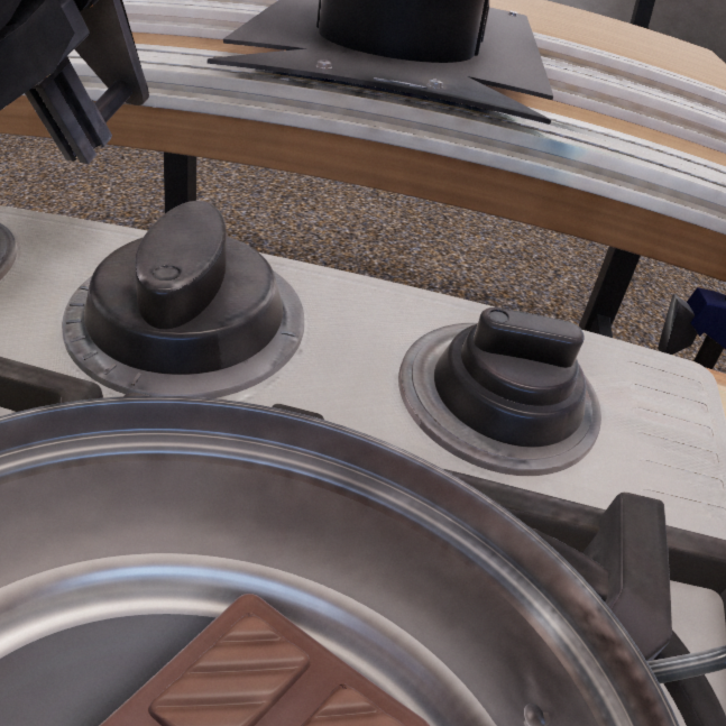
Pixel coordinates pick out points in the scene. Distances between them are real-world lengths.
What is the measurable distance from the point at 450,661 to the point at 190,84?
0.285 m

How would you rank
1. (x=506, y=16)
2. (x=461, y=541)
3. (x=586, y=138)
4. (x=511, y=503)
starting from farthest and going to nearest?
(x=506, y=16), (x=586, y=138), (x=511, y=503), (x=461, y=541)

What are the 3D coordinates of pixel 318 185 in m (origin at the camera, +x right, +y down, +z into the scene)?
(-0.088, -0.365, 1.426)

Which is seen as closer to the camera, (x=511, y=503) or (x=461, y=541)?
(x=461, y=541)

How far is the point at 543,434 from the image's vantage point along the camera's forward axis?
0.148 meters

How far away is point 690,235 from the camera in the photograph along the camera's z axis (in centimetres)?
30.2

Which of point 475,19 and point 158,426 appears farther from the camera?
point 475,19

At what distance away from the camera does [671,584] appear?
5.09 inches

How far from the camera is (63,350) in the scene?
154 mm

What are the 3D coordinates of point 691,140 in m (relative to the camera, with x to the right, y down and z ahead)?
(0.204, -0.137, 0.392)

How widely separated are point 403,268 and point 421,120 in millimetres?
934

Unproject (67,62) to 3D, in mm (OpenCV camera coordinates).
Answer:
(-66, -70, 143)

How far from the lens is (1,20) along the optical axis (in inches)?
4.53

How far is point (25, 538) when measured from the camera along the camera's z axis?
0.259 ft

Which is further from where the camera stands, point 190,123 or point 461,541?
point 190,123

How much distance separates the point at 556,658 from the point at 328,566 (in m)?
0.032

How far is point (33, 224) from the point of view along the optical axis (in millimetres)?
194

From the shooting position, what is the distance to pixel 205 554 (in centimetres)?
9.1

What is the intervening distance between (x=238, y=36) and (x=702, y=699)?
328mm

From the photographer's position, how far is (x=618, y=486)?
0.148 metres

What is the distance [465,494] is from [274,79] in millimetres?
266

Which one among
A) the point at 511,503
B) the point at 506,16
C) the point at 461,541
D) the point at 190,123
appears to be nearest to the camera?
the point at 461,541

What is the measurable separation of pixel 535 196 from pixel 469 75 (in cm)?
6.5
